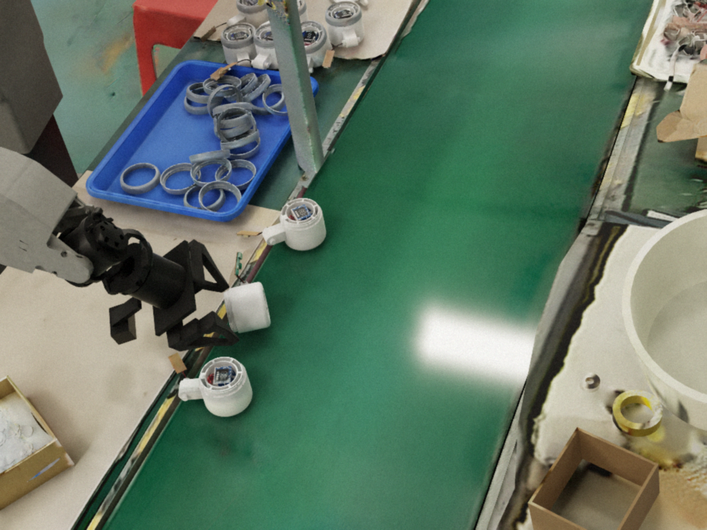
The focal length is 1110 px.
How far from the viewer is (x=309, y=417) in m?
1.313

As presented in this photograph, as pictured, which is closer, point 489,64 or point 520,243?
point 520,243

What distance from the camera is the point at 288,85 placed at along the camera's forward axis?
1.500 metres

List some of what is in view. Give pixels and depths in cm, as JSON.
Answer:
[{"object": "yellow cardboard box", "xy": [30, 467], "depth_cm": 125.4}, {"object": "grey metal post", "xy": [308, 132], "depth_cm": 155.2}, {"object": "white module", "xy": [251, 315], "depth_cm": 137.8}, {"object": "loose ring", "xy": [195, 166], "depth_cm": 161.4}]

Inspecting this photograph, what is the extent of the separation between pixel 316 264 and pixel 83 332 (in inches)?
12.49

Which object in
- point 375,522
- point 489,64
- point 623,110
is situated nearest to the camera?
point 375,522

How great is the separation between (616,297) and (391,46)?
652mm

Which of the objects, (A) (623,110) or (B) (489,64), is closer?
(A) (623,110)

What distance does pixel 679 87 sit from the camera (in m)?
1.649

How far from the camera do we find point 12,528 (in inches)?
49.11

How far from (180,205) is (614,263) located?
1.950ft

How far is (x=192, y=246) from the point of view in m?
1.356

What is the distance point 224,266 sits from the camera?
1.497 m

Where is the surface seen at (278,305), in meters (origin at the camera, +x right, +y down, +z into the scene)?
(-0.097, 0.052, 1.443)

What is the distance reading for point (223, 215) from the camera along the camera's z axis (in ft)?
5.003

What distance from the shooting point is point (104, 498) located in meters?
1.263

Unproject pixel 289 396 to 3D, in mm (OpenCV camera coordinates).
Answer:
(-77, 158, 1338)

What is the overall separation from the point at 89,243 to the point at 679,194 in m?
0.783
